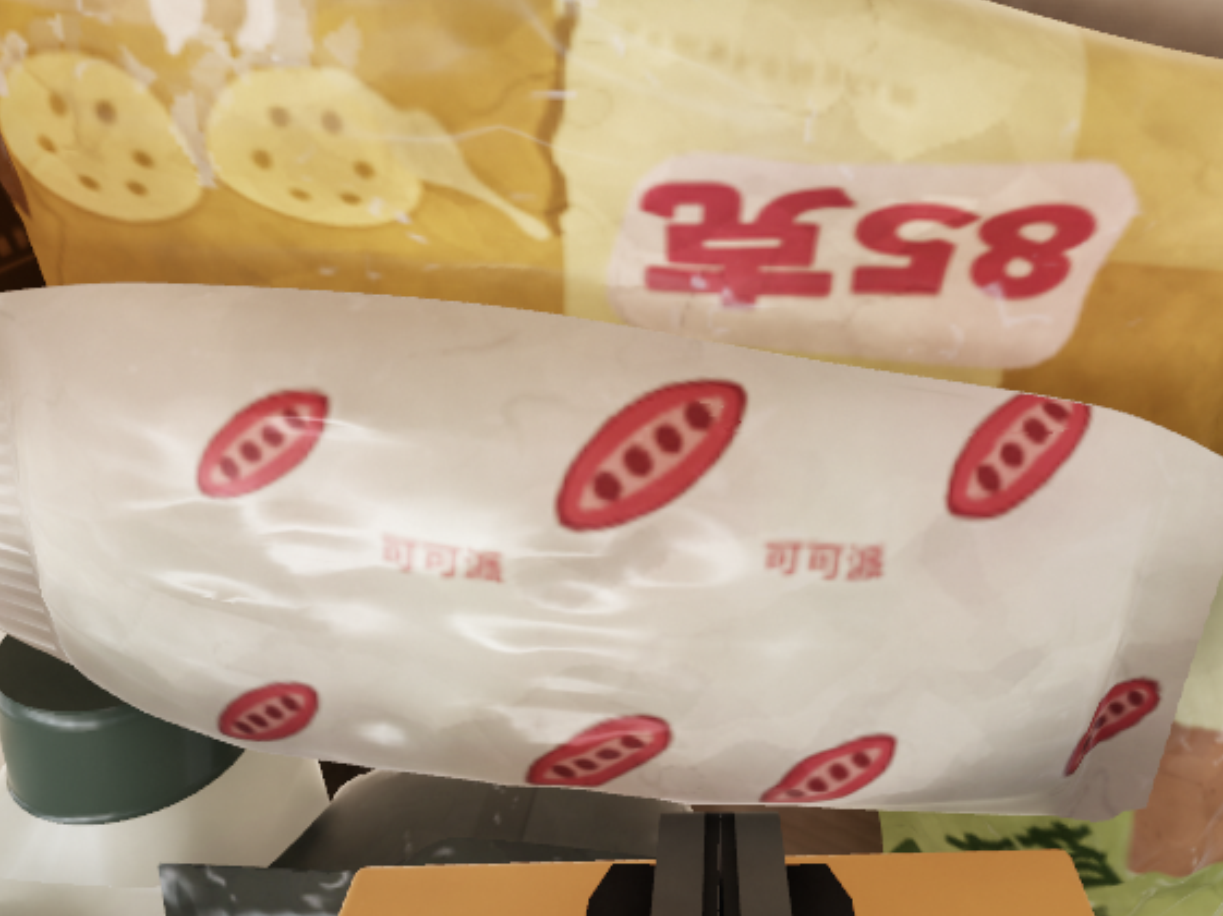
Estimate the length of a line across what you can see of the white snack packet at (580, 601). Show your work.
Real size ≈ 5.7 cm
Edge pixels: (557, 787), (615, 325)
Size in pixels = √((615 - 557)² + (787 - 325)²) = 466 px
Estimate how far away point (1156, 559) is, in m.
0.128
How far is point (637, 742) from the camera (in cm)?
11.7
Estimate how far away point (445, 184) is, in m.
0.111
